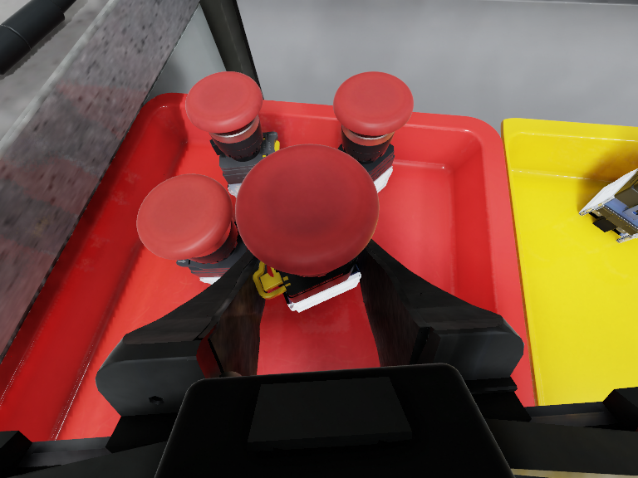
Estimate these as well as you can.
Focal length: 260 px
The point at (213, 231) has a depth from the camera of 9.6 cm.
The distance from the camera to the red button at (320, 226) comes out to 6.0 cm.
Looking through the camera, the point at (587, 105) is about 28.2 cm away.
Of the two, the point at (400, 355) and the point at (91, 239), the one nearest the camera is the point at (400, 355).
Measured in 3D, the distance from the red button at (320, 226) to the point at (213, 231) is 5.4 cm.
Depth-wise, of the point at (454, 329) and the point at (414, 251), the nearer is the point at (454, 329).
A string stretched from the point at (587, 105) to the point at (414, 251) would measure 30.1 cm.
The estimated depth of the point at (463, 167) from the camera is 17.5 cm.
